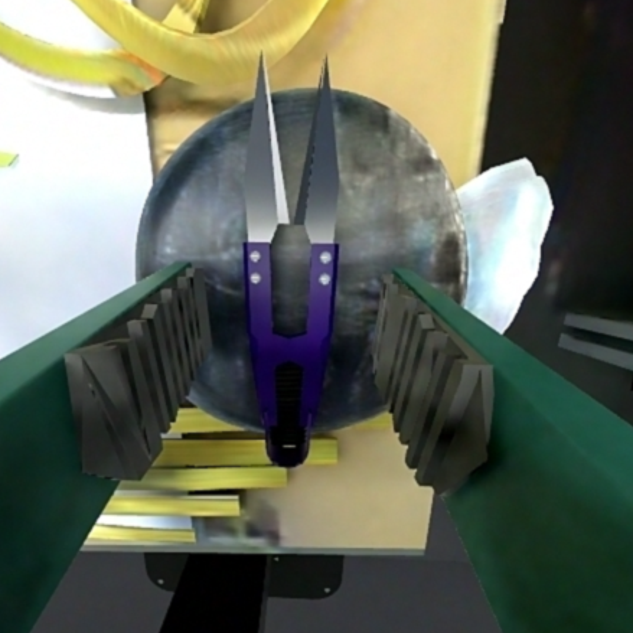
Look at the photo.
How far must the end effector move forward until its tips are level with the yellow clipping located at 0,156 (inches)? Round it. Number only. 3
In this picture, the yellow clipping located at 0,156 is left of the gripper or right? left
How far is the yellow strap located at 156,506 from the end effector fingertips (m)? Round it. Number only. 0.17
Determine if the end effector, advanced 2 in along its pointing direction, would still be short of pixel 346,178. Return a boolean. false
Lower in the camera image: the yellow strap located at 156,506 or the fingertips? the yellow strap located at 156,506
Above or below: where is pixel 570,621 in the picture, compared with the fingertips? below
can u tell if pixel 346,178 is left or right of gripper right
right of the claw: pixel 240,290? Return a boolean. false
